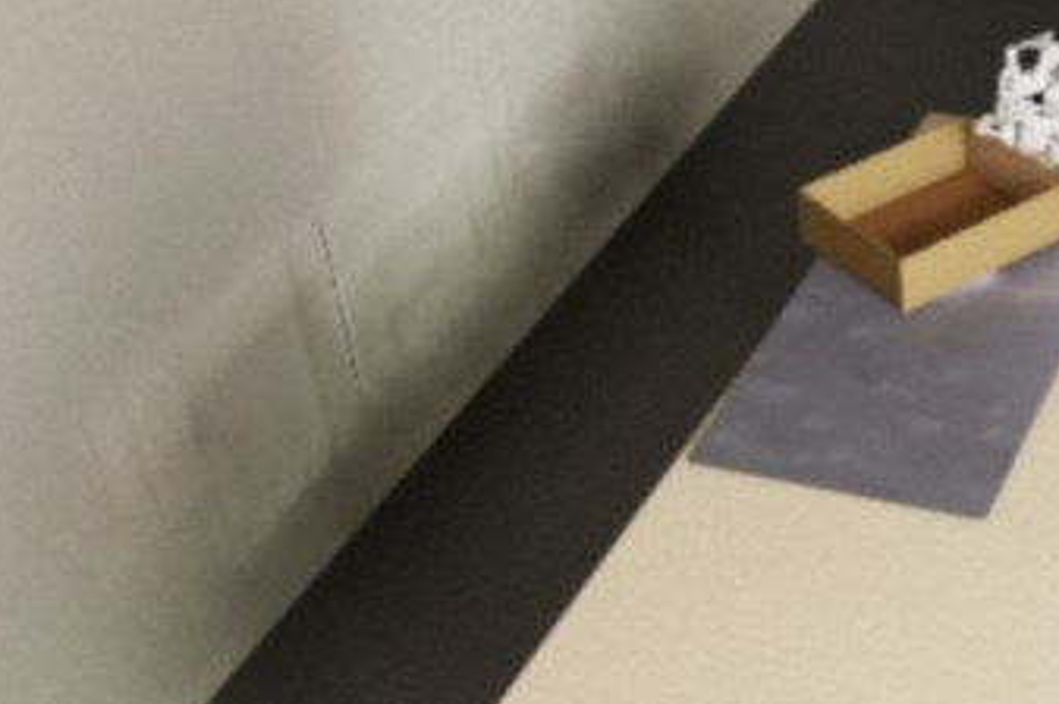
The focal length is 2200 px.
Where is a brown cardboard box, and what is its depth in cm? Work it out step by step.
Location: (900, 243)
Edge pixels: (829, 260), (1042, 163)
Apparent span = √((1042 - 829)² + (260 - 163)²) = 234 px
Actual span ≈ 33.7 cm
Depth = focal length · actual span / apparent span = 2200 · 33.7 / 234 = 316.8 cm
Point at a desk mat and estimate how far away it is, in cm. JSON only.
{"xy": [872, 394], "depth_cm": 287.6}
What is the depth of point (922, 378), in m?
2.894
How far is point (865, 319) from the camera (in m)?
3.013
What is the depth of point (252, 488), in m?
3.596
